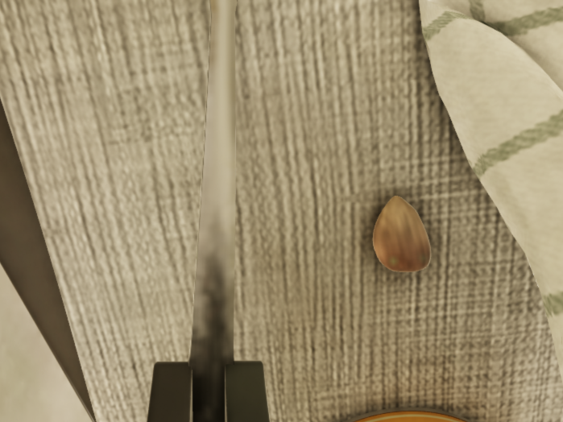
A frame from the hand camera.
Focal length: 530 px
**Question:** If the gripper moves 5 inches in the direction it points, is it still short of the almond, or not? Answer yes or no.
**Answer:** no

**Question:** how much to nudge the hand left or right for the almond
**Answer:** right 2.0 inches

